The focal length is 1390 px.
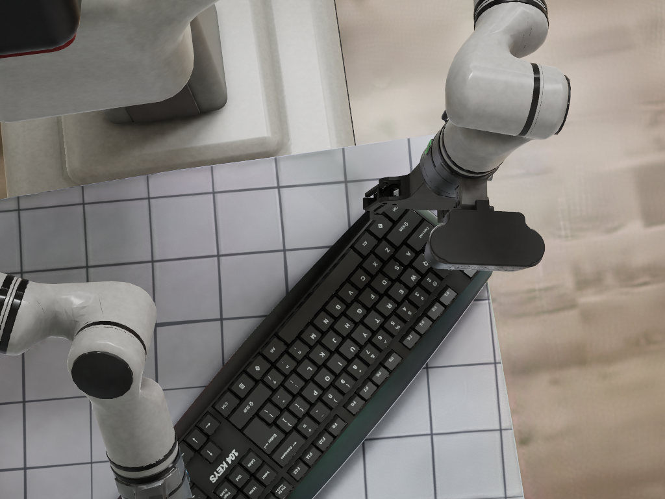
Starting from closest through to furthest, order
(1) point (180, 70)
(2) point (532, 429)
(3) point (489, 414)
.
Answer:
(1) point (180, 70)
(3) point (489, 414)
(2) point (532, 429)

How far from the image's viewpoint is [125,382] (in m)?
1.037

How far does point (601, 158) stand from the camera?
7.345 ft

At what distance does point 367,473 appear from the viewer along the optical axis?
140.7cm

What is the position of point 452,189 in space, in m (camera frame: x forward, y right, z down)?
(1.209, 0.105, -0.052)

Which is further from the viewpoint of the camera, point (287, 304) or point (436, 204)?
point (287, 304)

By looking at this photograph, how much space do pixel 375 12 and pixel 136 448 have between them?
134.6 centimetres

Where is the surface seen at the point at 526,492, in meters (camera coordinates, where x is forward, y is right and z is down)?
(2.140, 0.298, 0.374)

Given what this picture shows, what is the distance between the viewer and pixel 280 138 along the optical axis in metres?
1.920

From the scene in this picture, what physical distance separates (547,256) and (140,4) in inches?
50.10

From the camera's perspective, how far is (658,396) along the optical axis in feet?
7.091

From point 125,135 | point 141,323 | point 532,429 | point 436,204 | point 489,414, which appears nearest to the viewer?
point 141,323

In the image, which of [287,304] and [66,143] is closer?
[287,304]

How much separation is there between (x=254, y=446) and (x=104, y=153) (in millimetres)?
649

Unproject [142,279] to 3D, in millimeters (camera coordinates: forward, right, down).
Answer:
(1454, -199, 31)

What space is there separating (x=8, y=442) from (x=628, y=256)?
1134 millimetres

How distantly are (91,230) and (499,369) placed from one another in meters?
0.450

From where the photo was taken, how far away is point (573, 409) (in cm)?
216.2

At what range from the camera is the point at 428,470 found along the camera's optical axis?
55.35 inches

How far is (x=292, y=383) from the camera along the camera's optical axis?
140.6cm

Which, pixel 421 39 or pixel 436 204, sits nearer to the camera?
pixel 436 204

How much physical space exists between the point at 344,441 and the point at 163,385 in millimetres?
197

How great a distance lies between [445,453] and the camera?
1409mm
